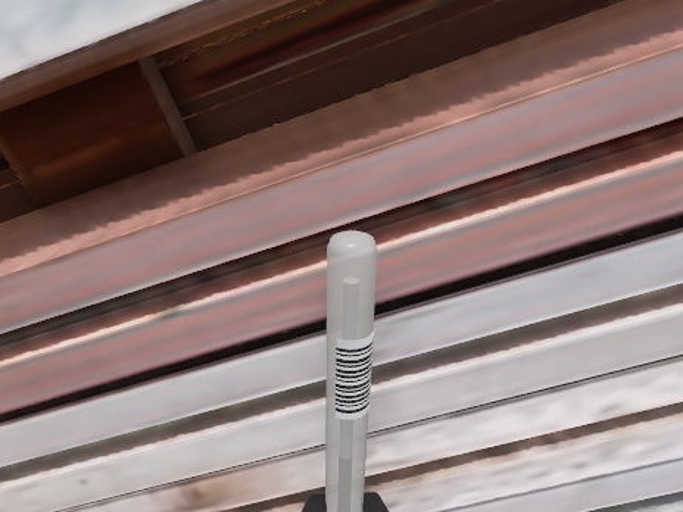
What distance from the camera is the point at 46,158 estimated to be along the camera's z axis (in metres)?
0.193

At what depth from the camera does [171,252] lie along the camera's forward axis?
116 mm

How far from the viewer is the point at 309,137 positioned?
0.144 m

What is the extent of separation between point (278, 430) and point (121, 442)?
0.165 feet

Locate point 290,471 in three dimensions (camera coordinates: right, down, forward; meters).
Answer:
(-0.015, 0.064, 0.144)

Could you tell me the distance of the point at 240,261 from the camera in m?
0.131

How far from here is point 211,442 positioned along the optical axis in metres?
0.139

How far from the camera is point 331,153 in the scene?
0.116m

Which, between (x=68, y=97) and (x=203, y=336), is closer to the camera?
(x=203, y=336)

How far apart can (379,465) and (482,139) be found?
0.095 meters

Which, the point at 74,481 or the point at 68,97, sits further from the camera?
the point at 68,97

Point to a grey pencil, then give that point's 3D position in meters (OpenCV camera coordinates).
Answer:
(352, 286), at (0.002, 0.005, 0.088)

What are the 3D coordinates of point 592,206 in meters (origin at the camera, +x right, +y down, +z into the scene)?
(0.055, -0.011, 0.115)

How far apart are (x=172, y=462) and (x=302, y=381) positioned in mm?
48

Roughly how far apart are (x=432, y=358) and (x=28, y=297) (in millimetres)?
104

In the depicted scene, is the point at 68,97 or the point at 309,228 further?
the point at 68,97

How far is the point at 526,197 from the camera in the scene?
0.117m

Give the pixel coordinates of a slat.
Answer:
(571, 506)

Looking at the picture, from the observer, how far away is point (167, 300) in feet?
0.426
